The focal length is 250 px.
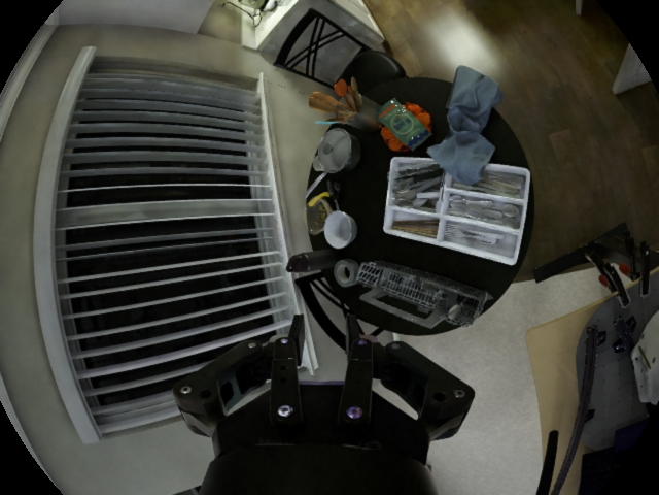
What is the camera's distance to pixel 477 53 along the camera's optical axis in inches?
43.27

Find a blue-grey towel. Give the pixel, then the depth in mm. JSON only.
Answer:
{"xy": [466, 149], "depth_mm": 663}

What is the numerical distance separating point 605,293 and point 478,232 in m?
1.078

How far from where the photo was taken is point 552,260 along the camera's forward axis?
1008mm

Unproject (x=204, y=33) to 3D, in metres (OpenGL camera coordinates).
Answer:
(-0.832, 1.421, -1.083)

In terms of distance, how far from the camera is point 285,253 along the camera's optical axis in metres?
1.257

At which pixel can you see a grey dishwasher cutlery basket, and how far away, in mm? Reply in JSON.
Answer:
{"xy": [386, 268], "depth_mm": 861}

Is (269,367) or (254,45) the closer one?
(269,367)

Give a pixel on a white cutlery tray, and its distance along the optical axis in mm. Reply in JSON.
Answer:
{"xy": [493, 255], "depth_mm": 669}

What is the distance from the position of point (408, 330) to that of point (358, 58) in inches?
61.70

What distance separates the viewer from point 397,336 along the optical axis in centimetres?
179.1

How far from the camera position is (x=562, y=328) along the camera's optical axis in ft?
1.167

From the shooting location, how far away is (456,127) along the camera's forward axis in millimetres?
688

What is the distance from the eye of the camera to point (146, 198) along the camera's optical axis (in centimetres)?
94.4

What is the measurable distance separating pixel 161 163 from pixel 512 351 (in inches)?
89.03

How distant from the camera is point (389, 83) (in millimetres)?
873

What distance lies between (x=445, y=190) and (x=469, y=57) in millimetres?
1283

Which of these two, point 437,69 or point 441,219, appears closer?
point 441,219

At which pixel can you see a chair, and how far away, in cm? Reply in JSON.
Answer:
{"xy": [379, 64], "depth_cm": 116.8}

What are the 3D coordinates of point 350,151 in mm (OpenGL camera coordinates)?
(85, 388, -956)

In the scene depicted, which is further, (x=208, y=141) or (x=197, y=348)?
(x=208, y=141)

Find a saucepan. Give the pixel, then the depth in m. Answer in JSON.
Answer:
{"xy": [349, 167], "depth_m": 1.033}
